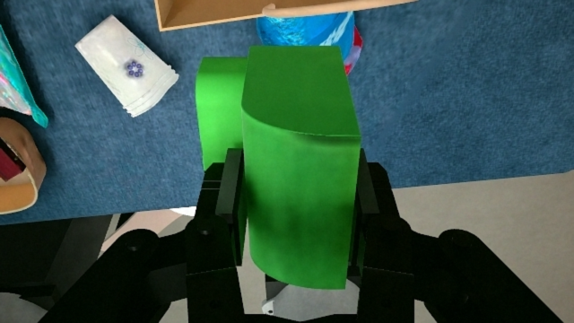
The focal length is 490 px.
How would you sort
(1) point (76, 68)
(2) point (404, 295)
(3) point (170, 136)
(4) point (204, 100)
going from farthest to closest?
(3) point (170, 136) → (1) point (76, 68) → (4) point (204, 100) → (2) point (404, 295)

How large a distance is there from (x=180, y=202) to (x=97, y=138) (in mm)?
142

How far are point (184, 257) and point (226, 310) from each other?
0.101ft

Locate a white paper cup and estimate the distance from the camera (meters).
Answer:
(144, 73), 0.510 meters

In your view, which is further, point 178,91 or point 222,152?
point 178,91

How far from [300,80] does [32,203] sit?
55.1cm

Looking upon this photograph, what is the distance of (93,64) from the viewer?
0.505 metres

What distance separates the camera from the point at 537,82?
606 millimetres

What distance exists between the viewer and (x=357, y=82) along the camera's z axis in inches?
23.34

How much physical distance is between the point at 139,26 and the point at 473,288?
1.649 feet

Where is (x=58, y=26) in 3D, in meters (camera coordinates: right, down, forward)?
(-0.250, -0.148, 0.533)

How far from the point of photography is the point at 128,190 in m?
0.667

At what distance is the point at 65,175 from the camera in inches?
25.47

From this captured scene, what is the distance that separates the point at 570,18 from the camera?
561 mm

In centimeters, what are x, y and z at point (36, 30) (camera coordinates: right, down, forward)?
(-27.5, -14.3, 53.5)

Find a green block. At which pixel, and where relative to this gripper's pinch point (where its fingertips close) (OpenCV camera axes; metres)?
(294, 192), offset (-0.001, 0.003, -0.026)

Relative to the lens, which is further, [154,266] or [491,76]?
[491,76]

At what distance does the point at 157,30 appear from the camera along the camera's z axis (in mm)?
542

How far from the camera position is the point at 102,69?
0.504 metres
